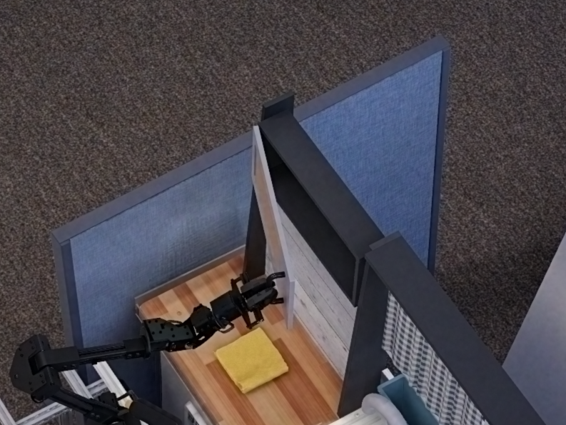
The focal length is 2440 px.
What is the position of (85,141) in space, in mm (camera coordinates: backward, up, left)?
(-5344, 156, 432)

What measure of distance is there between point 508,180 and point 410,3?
530mm

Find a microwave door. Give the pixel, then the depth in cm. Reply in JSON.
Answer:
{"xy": [267, 201], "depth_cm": 411.1}

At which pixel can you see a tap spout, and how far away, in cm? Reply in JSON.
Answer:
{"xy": [397, 419], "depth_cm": 412.3}

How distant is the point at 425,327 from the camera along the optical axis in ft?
12.695

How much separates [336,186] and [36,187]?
4.472 ft

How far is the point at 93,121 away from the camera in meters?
5.375

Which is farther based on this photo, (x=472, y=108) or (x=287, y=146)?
(x=472, y=108)

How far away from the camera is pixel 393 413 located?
4.123m

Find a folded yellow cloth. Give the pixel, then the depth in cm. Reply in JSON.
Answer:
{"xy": [253, 363], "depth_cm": 441.8}

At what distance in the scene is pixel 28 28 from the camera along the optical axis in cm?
551.8

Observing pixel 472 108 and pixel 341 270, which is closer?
pixel 341 270

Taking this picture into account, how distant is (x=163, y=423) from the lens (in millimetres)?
3937

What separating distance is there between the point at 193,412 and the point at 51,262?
79.6 centimetres

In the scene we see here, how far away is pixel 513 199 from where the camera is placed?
17.349 feet

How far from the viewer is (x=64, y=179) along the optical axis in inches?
208.06

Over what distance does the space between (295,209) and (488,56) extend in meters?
1.427

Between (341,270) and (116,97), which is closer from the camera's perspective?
(341,270)

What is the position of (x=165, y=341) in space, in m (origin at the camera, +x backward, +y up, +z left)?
(-4.037, -0.212, 0.195)

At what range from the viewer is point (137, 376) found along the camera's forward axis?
4.719 m
